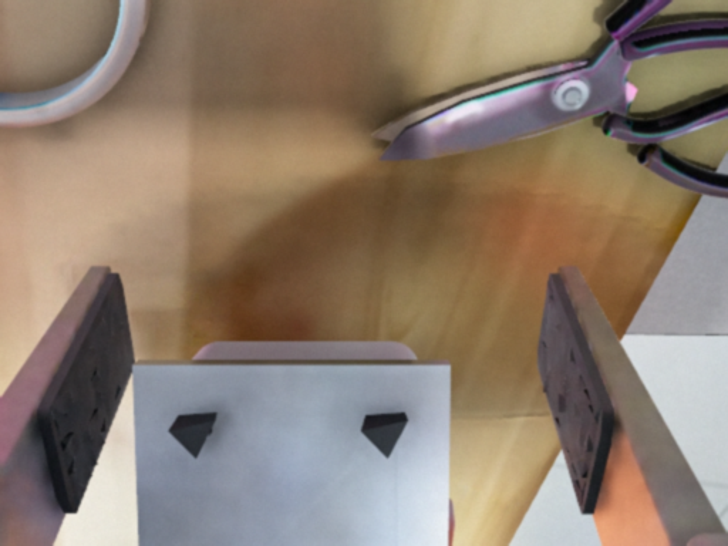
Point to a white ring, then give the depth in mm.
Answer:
[60, 108], 227 mm

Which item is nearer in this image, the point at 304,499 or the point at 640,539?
the point at 304,499

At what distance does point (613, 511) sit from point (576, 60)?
13.6 centimetres

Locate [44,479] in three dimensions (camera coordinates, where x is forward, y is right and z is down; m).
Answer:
(0.133, -0.052, 0.034)

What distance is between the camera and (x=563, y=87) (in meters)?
0.225

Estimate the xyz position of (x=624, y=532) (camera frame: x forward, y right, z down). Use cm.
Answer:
(12.4, 4.0, 4.0)

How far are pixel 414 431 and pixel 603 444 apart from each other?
0.237 ft

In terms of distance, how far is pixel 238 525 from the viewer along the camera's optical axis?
0.231ft

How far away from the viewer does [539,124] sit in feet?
0.764

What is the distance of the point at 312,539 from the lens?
0.232 ft

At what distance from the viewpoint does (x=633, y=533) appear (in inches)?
4.74

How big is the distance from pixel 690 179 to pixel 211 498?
208 millimetres

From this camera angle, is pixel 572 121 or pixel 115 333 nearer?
pixel 115 333

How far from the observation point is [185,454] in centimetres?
7.0

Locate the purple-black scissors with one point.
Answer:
(437, 127)

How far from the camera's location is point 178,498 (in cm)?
7.0

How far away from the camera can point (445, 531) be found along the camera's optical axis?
0.231 ft

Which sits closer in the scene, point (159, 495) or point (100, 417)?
point (159, 495)
